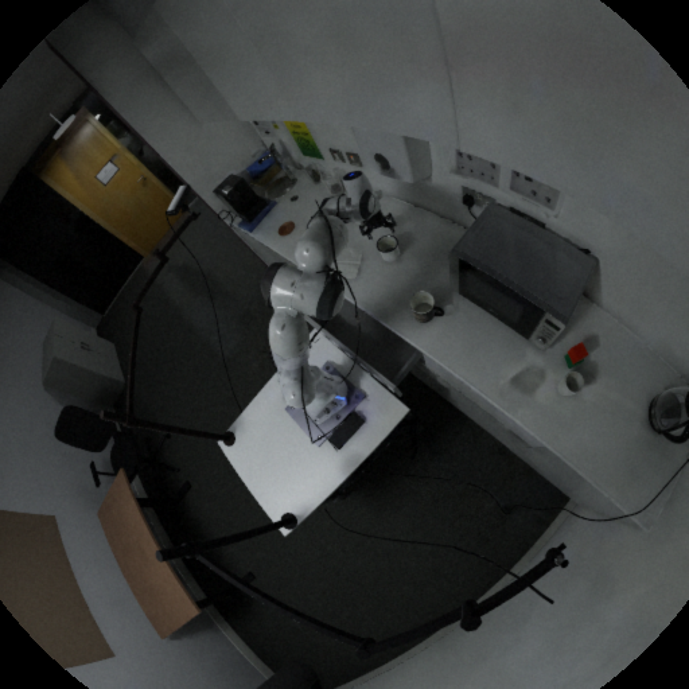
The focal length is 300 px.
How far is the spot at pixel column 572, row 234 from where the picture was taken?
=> Roughly 28.5 inches from the viewpoint.
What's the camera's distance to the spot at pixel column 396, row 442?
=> Roughly 71.7 inches.
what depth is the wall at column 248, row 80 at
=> 27.1 inches or so.
